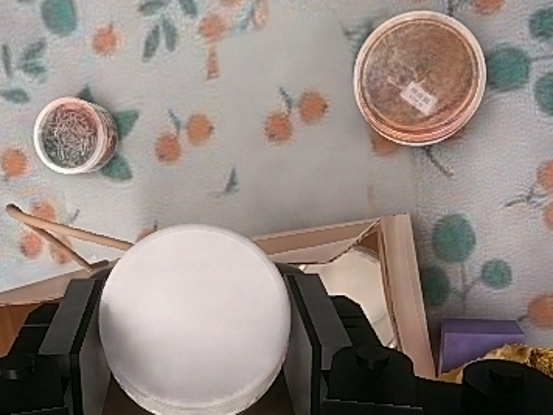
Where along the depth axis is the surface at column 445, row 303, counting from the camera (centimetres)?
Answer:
about 56.9 centimetres
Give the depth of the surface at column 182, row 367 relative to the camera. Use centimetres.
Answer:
about 13.8 centimetres
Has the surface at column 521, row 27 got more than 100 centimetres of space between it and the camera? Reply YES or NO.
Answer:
NO
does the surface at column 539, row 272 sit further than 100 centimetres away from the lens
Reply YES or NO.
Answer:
NO
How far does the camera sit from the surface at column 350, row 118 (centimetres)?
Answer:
about 57.4 centimetres
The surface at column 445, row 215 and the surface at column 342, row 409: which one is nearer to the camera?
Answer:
the surface at column 342, row 409
